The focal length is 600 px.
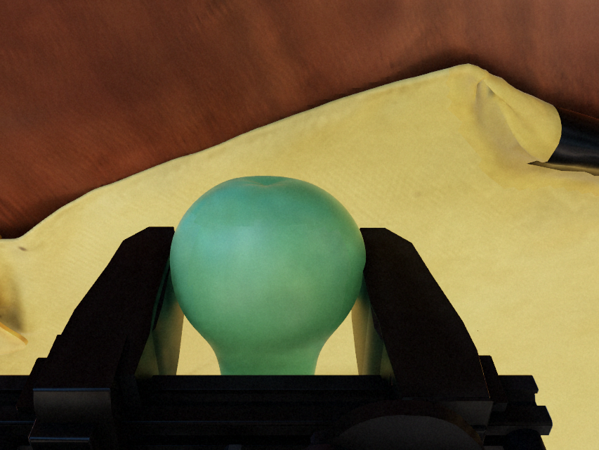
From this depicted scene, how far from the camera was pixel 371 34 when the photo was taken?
14.6 cm

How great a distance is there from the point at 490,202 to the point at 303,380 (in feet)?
0.324

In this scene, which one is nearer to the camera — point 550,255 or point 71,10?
point 71,10

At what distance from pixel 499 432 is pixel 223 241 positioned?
5.9 centimetres

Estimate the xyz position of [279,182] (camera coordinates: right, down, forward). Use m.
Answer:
(-0.004, -0.009, 0.125)

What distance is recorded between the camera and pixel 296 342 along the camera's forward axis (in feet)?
0.384

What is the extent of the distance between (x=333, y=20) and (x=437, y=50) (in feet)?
0.088

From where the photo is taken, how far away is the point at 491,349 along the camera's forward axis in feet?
0.784

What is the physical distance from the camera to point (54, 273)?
0.212 m

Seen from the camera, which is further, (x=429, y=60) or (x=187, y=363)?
(x=187, y=363)

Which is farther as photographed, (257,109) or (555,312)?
(555,312)

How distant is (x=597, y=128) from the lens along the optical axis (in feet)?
0.499

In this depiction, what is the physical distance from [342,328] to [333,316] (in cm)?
11.7

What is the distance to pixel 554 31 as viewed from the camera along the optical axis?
0.474ft

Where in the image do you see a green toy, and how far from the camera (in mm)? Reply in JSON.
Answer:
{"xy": [268, 297], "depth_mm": 110}

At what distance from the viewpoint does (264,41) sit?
0.486ft

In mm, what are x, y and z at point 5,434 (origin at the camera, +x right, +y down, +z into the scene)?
(-49, 35, 100)

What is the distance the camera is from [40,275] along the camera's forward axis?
213 mm
